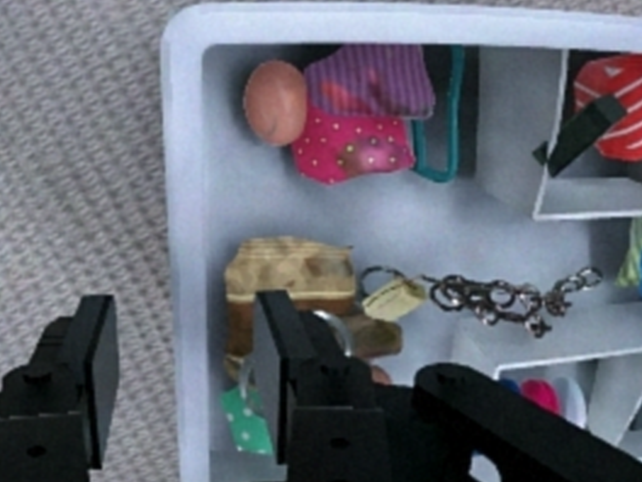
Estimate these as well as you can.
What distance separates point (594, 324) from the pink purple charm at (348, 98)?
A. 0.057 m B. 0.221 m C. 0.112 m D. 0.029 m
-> C.
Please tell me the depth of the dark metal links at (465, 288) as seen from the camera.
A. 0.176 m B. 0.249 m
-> A.
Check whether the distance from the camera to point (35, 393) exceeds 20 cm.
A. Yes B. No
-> B.
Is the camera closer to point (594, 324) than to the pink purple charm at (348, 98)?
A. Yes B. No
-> B.
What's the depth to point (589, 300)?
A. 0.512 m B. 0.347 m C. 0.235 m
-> C.
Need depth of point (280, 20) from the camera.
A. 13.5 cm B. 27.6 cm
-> A.
